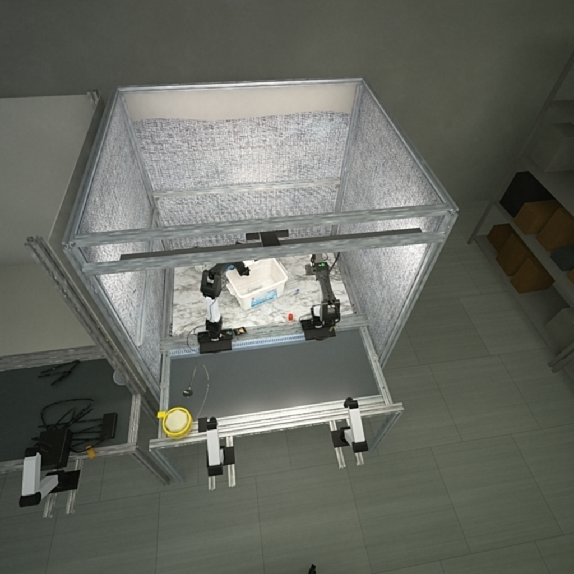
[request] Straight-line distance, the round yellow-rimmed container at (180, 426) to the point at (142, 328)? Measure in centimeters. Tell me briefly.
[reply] approx 50 cm
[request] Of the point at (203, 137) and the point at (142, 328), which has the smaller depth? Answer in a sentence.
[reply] The point at (142, 328) is nearer.
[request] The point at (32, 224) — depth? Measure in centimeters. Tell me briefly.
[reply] About 229 cm.
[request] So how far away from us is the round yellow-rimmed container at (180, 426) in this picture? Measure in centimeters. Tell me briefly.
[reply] About 176 cm from the camera.
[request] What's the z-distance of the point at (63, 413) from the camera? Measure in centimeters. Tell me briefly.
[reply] Approximately 186 cm.
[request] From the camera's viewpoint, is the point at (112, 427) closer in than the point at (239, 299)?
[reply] yep
